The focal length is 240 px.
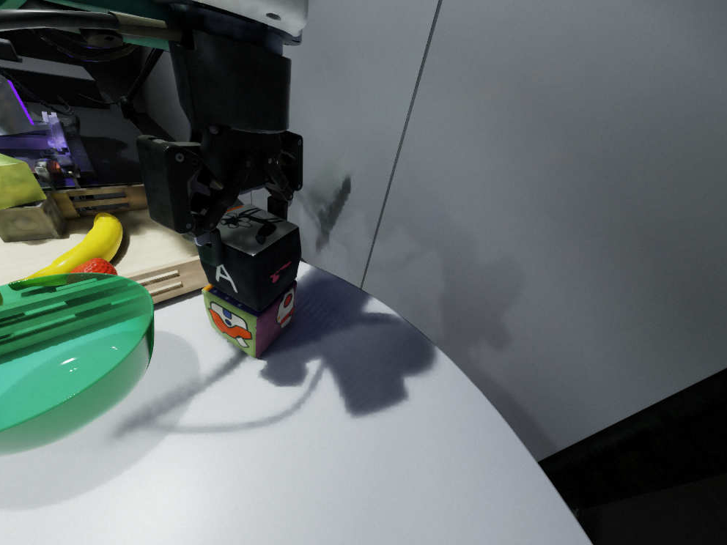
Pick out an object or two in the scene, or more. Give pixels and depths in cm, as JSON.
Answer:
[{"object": "grey toy block", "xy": [20, 228], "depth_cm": 34.6}, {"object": "colourful toy cube", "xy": [223, 313], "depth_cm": 27.1}]

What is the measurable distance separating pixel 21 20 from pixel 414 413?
15.01 inches

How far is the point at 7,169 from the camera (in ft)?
1.03

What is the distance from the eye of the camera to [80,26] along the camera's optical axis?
9.9 cm

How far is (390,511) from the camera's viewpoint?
219 mm

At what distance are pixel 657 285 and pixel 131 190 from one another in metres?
1.14

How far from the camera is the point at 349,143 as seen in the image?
1.03 m

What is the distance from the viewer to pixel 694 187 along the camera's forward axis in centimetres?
48.2

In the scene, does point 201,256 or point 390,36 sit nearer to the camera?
point 201,256

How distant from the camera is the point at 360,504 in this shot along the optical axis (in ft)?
0.72

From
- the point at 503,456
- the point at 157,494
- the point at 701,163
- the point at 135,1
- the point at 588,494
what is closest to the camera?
the point at 135,1

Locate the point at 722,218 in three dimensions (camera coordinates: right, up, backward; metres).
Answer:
(0.699, 0.107, -0.472)

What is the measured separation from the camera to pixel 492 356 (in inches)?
35.82

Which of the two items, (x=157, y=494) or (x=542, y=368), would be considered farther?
(x=542, y=368)

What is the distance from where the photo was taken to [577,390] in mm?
752

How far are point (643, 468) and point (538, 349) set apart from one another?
0.40 metres

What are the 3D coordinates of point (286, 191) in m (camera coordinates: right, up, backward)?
(-0.083, 0.088, -0.255)

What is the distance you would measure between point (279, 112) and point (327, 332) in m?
0.27
